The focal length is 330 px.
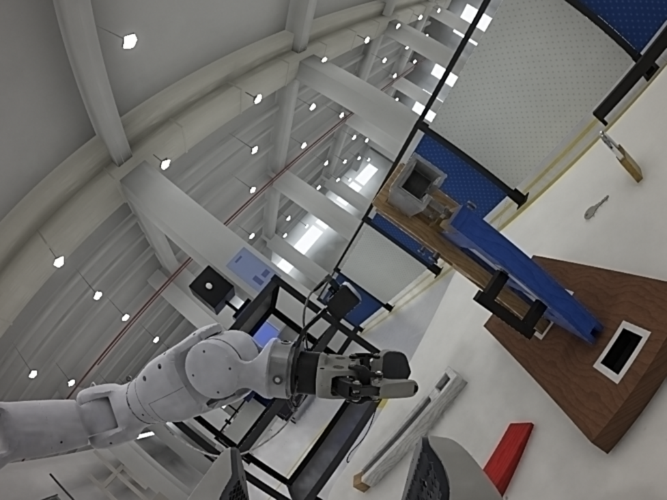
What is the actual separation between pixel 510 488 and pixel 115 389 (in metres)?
0.569

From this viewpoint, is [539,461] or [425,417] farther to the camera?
[425,417]

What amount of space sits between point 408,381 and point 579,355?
210 mm

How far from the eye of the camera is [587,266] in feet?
0.771

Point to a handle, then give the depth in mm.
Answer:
[527,321], 191 mm

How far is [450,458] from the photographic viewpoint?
69 millimetres

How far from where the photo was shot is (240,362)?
0.367 meters

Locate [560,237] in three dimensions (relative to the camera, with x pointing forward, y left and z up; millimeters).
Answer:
(363, -300, 17)

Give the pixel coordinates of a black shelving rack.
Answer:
(306, 474)

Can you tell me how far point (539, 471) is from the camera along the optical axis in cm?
16.7

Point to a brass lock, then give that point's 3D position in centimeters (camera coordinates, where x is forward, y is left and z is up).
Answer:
[623,154], at (24.2, -30.7, 10.1)

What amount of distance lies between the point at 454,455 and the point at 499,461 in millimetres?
203

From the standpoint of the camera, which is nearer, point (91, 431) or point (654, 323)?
point (654, 323)

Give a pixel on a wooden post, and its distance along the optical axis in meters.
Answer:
[432, 241], 0.260 meters

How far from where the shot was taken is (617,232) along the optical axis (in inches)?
9.67

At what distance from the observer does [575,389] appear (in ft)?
0.546

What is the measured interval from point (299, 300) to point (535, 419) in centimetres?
125.2

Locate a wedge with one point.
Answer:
(513, 445)

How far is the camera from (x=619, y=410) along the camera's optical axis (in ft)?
0.396

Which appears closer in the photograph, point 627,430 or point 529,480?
point 627,430

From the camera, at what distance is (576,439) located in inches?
6.21

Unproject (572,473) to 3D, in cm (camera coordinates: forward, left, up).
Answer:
(13.9, -15.6, -14.6)
